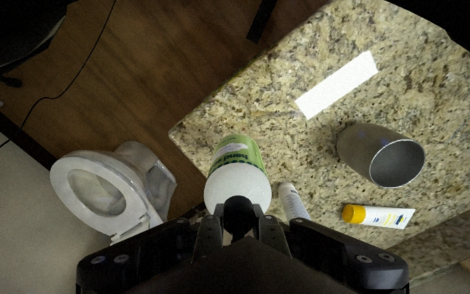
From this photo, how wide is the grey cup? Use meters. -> I'd estimate 0.082 metres.
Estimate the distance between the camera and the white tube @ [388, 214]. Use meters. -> It's 0.423 metres away.
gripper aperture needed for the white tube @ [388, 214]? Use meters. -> Something like 0.046 metres.
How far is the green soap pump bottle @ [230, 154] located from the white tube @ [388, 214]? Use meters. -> Just about 0.428 metres.
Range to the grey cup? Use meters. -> It's roughly 0.280 metres from the lens.
